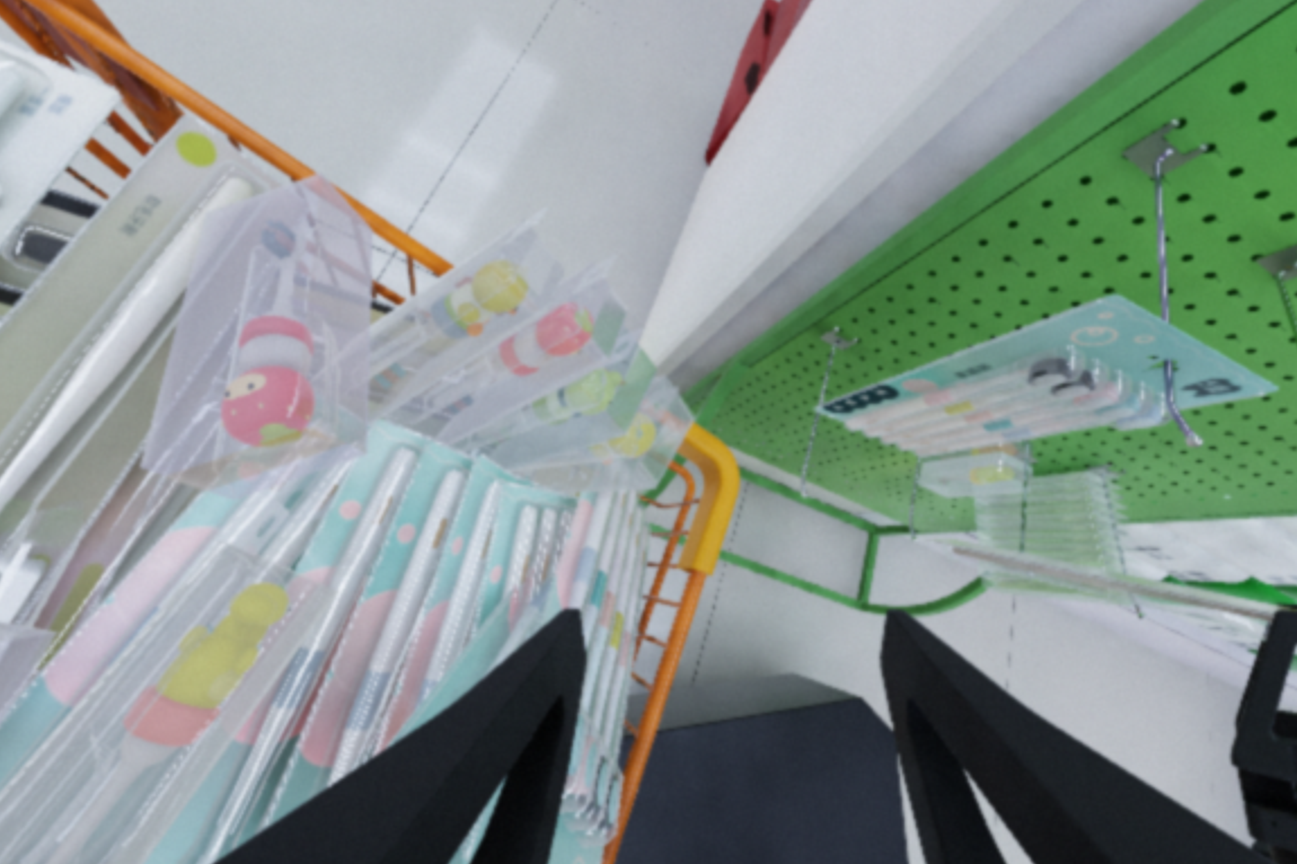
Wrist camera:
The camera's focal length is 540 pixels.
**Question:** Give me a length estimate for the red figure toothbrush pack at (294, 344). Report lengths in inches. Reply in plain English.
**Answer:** Estimated 5.1 inches.

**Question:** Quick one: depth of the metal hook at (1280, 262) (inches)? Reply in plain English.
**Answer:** Its depth is about 13.6 inches.

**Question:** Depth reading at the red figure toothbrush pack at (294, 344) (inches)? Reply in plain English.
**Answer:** 7.1 inches, roughly.

